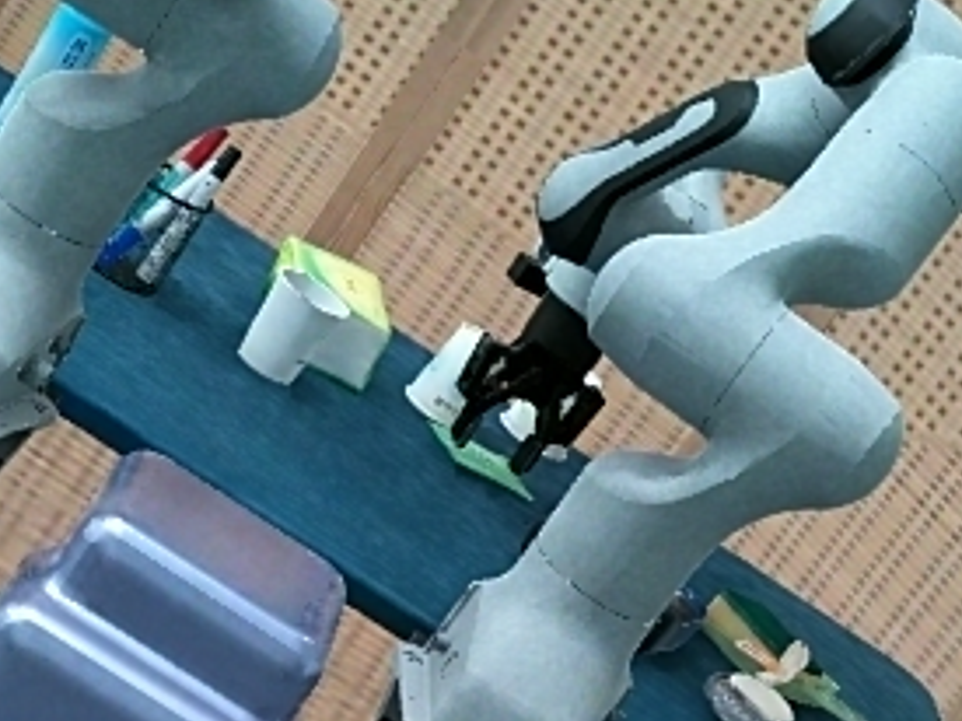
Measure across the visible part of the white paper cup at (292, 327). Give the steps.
Physical span ≈ 6.1 cm
Endpoints: (259, 311), (321, 342)
Apparent span = √((321 − 259)² + (342 − 311)²) = 69 px
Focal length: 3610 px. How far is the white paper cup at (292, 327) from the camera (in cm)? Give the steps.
Depth = focal length × physical span / apparent span = 3610 × 6.1 / 69 = 319.1 cm
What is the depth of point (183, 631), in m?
2.63
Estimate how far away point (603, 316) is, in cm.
263.0
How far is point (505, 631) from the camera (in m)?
2.67
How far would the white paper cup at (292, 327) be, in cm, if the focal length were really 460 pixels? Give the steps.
Depth = focal length × physical span / apparent span = 460 × 6.1 / 69 = 40.7 cm
